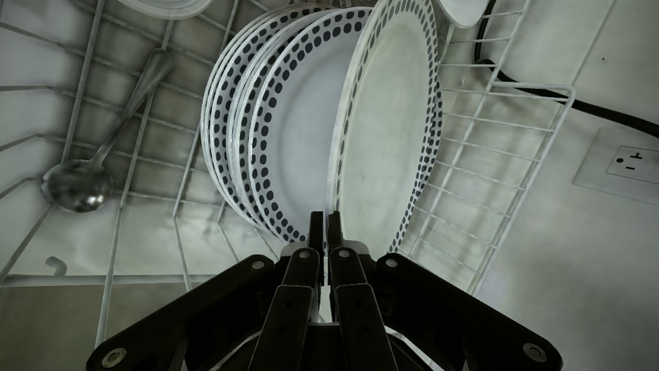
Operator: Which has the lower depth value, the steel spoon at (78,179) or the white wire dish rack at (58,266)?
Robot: The white wire dish rack
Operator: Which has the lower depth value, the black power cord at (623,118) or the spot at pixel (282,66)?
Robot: The spot at pixel (282,66)
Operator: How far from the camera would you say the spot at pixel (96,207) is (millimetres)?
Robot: About 241 millimetres
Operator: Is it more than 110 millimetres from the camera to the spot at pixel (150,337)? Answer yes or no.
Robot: No
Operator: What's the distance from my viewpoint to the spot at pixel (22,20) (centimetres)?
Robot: About 19.6 centimetres
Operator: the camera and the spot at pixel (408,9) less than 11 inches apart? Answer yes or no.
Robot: Yes
